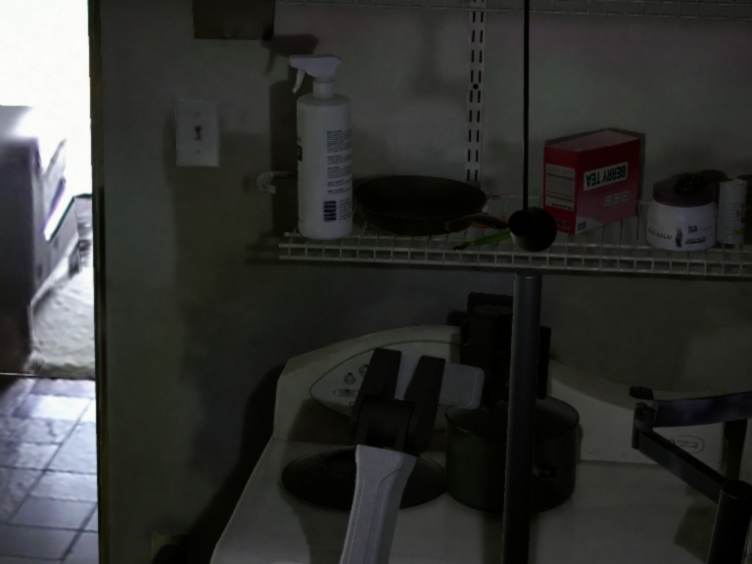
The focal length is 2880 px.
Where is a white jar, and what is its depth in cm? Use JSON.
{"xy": [697, 234], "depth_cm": 419.4}
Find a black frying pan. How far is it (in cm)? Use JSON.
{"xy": [459, 211], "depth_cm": 437.6}
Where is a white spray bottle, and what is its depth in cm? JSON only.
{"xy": [321, 169], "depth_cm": 421.0}
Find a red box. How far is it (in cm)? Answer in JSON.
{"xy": [589, 177], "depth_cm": 426.6}
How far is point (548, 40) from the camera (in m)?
4.44
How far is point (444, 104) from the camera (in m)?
4.49
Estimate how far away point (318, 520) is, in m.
4.03
